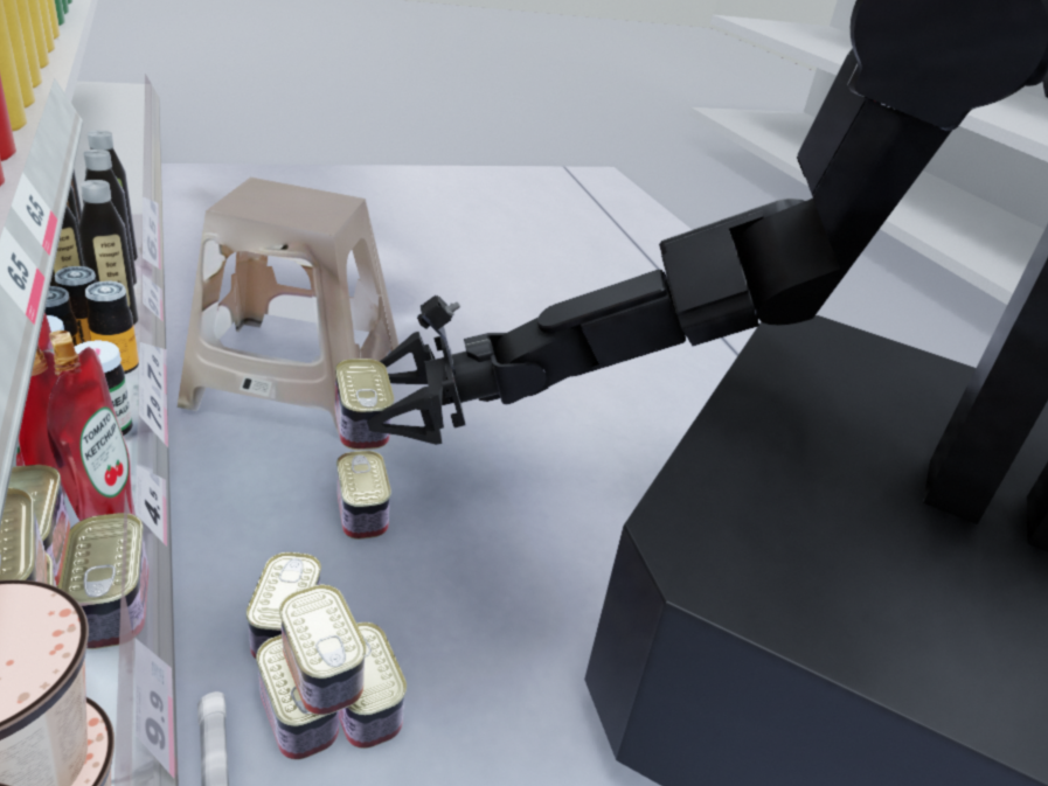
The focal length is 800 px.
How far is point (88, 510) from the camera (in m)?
0.703
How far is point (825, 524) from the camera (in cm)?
72.3
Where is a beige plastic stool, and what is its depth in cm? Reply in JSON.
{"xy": [268, 216], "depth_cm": 102.8}
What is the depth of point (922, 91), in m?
0.541
